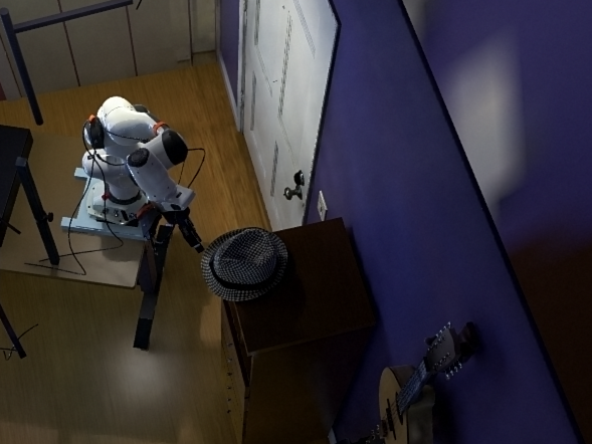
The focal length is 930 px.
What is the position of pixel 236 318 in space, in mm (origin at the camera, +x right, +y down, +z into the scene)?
(-204, 334, 3229)

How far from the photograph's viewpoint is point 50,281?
14.497 feet

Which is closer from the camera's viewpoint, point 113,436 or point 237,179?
point 113,436

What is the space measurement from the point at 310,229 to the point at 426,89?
3.340 ft

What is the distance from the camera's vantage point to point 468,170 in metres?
1.900

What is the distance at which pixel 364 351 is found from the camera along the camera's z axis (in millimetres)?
3202

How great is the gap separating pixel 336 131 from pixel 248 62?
140.2cm

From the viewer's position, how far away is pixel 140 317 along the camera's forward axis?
4210mm

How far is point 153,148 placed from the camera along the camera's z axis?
2.629m

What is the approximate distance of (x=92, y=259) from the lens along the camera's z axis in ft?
11.698

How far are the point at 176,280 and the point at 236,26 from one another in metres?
1.230

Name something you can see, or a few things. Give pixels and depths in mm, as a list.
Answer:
- wooden cabinet [286,337]: 2810 mm
- light wooden mandolin [408,428]: 2331 mm
- cabinet top drawer [236,350]: 3189 mm

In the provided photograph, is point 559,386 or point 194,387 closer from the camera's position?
point 559,386

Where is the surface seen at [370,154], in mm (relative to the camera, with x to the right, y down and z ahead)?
(207, -189, 2590)

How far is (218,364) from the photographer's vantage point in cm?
429.5

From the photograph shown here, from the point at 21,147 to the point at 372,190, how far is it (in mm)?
1642

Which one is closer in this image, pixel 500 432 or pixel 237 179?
pixel 500 432

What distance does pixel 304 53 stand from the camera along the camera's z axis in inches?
123.24
